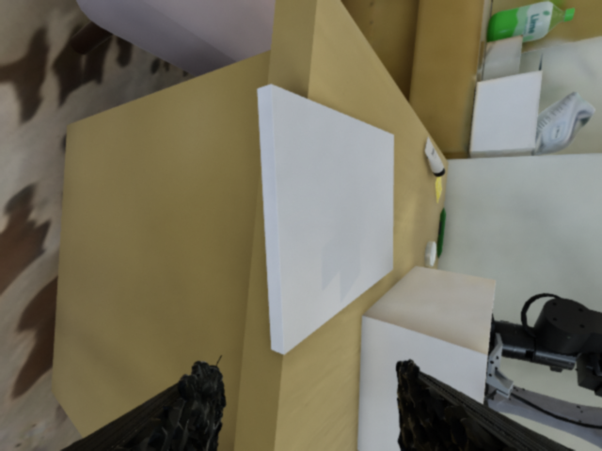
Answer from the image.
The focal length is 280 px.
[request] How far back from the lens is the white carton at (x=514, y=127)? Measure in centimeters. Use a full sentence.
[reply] Relative to the camera, the white carton at (x=514, y=127) sits at a depth of 76.5 centimeters.
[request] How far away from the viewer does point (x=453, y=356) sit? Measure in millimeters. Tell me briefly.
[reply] From the lens, point (x=453, y=356) is about 326 millimeters away.
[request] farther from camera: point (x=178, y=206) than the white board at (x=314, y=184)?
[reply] Yep
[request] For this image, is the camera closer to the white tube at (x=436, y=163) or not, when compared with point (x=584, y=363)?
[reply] Nope
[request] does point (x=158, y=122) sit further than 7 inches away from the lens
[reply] Yep
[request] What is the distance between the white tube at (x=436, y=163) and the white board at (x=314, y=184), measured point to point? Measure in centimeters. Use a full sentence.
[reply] A straight line from the white tube at (x=436, y=163) to the white board at (x=314, y=184) would be 48.2 centimeters long.
